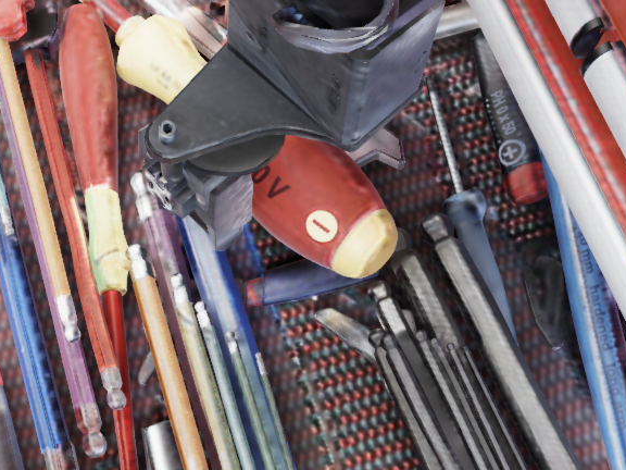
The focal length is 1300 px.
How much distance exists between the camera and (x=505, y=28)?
33.2 centimetres

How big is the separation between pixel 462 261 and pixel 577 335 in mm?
41

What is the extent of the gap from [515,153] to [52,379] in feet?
0.524

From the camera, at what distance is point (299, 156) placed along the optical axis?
1.229ft

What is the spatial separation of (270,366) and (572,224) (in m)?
0.101

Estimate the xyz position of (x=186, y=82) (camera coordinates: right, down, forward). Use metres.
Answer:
(-0.039, -0.047, 0.397)

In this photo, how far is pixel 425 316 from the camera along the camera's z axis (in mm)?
383

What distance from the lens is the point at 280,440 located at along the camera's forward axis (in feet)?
1.169

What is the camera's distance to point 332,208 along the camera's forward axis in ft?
1.213

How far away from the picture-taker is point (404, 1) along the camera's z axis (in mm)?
289

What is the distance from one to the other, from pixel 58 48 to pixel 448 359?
0.545 ft

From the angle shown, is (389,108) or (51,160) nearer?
(389,108)

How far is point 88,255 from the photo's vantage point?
1.226ft

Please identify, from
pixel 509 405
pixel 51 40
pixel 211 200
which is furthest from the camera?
pixel 51 40

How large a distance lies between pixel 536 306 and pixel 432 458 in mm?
62

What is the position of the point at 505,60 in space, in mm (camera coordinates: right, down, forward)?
(49, -45, 332)

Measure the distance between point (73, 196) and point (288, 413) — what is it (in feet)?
0.293

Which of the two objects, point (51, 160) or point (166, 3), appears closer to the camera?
point (51, 160)

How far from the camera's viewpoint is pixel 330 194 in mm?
370

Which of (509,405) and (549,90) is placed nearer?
(549,90)

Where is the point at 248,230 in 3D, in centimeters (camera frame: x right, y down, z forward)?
(-2.0, -0.2, 40.3)

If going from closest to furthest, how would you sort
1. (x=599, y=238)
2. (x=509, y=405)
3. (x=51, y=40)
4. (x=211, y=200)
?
1. (x=599, y=238)
2. (x=211, y=200)
3. (x=509, y=405)
4. (x=51, y=40)

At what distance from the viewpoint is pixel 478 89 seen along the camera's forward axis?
0.431 m
